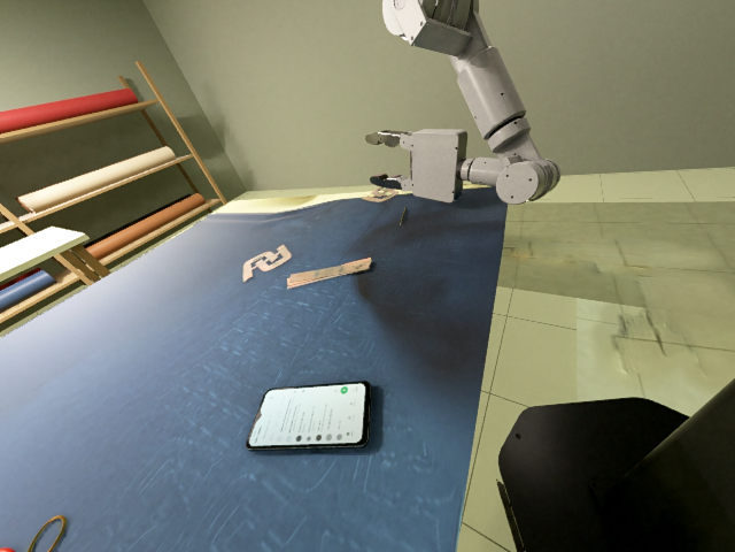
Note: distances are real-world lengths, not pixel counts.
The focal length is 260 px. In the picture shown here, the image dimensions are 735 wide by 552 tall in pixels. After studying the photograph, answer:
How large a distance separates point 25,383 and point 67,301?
397 mm

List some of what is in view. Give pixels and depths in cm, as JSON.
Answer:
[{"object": "pale interlocked template", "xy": [272, 258], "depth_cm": 70.3}, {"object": "black smartphone", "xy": [349, 413], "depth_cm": 31.8}]

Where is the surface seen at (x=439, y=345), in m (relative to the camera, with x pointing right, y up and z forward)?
(0.102, -0.099, 0.371)

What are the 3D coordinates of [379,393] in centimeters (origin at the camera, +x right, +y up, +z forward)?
(1.6, -15.3, 33.8)

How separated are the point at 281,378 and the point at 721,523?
0.58m

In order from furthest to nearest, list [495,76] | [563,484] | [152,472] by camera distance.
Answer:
[563,484] → [495,76] → [152,472]

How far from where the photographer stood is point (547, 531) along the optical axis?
1.772 feet

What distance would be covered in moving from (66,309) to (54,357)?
0.911 ft

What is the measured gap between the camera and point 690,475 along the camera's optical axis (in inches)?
13.56

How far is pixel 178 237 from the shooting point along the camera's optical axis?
1.06 m

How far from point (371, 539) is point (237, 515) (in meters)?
0.15

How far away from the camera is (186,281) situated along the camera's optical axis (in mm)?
732

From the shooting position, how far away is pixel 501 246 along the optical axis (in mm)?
505

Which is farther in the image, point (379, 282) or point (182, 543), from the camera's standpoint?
point (379, 282)

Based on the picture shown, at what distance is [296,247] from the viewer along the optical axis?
2.362ft

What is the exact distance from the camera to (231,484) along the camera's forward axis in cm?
29.9

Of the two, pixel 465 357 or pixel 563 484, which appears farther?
pixel 563 484

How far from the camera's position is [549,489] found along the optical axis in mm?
588
